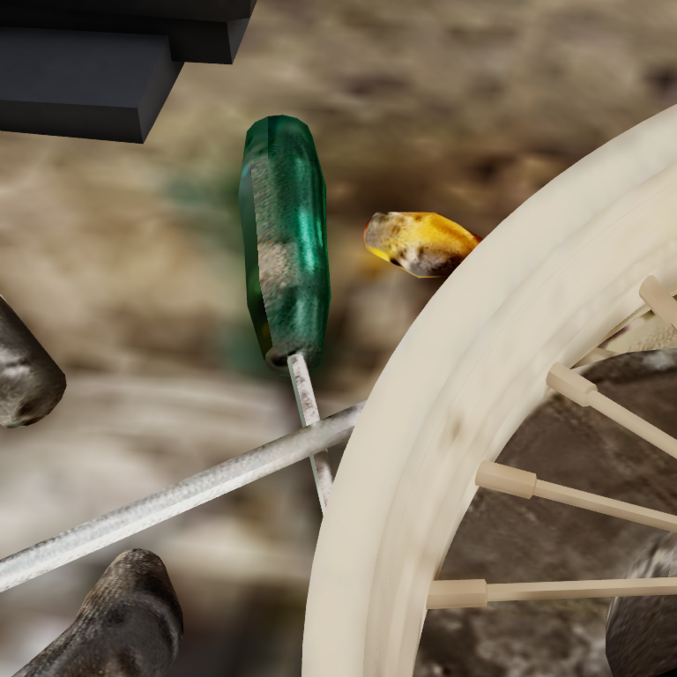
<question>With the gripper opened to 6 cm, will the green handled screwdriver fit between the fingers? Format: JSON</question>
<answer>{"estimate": true}</answer>
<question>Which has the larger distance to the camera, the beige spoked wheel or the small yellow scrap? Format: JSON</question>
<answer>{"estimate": "small yellow scrap"}</answer>
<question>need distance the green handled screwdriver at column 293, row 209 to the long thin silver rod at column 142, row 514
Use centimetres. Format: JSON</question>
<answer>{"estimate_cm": 11.9}</answer>
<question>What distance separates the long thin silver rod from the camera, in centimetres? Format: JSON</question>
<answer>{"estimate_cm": 73.5}</answer>
